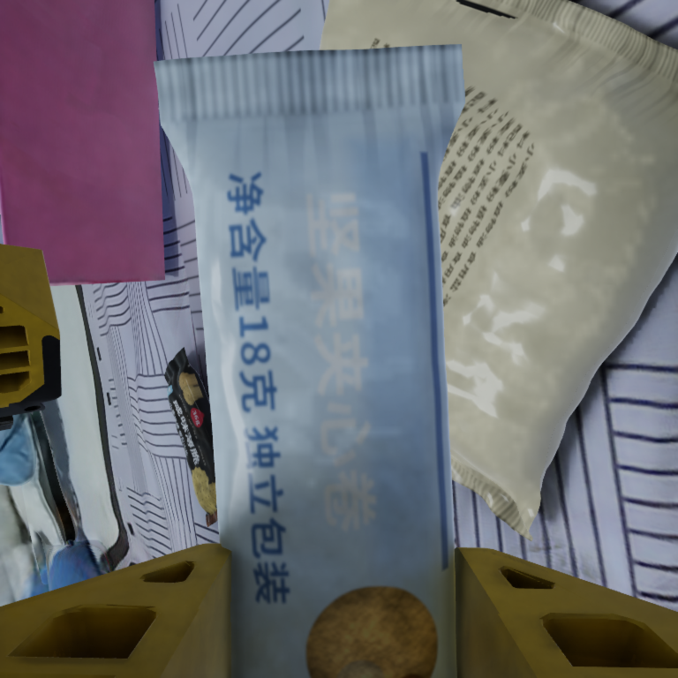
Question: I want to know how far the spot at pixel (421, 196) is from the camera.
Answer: Estimated at 8.1 cm.

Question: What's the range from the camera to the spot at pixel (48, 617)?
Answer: Depth: 6.5 cm.

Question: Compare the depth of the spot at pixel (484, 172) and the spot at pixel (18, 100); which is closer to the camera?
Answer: The spot at pixel (484, 172) is nearer.

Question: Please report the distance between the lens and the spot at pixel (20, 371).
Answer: Looks like 22.2 cm.

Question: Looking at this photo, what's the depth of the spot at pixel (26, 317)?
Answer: 20.7 cm, roughly.

